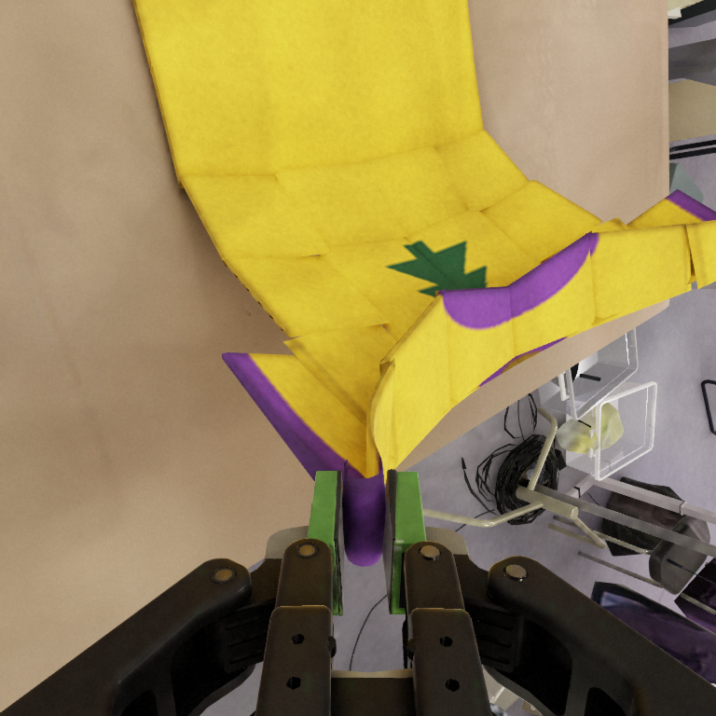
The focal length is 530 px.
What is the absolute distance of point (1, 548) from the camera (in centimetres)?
33.8

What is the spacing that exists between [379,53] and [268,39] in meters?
0.108

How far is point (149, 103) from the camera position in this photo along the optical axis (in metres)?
0.355

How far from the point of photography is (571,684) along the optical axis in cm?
10.6

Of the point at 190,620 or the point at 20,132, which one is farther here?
the point at 20,132

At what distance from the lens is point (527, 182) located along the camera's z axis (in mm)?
523

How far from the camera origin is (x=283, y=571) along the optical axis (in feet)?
0.394

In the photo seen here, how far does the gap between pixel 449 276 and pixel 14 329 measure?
30.7cm

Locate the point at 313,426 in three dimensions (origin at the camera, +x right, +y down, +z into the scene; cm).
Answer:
(-1.9, 2.9, 22.7)

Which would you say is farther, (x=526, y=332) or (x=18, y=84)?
(x=526, y=332)

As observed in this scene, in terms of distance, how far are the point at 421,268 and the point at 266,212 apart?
128 millimetres

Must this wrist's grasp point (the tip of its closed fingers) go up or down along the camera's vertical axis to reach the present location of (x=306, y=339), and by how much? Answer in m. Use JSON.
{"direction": "up", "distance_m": 0.056}

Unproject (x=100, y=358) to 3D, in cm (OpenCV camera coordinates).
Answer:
(-17.5, 0.0, 35.8)

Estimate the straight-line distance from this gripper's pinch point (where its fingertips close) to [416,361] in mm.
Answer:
122

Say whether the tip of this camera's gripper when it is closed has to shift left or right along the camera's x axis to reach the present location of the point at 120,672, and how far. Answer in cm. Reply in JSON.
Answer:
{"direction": "left", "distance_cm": 4.5}

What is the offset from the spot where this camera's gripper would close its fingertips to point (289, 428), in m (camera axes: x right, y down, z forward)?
(-0.029, -0.018, 0.042)

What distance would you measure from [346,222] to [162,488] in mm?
249

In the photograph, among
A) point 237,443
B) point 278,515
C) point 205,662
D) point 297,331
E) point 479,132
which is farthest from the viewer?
point 479,132

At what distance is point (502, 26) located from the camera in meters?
0.547

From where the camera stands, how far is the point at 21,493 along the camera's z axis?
0.341m

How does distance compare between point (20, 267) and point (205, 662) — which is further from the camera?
point (20, 267)

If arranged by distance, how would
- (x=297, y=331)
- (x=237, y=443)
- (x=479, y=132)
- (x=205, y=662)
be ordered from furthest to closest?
(x=479, y=132)
(x=237, y=443)
(x=297, y=331)
(x=205, y=662)

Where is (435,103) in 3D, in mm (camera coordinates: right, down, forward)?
(74, -240, 500)

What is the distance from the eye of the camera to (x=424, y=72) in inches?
19.18

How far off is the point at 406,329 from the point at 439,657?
0.924 feet

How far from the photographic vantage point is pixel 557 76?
0.613 meters

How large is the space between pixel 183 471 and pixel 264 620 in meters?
0.308
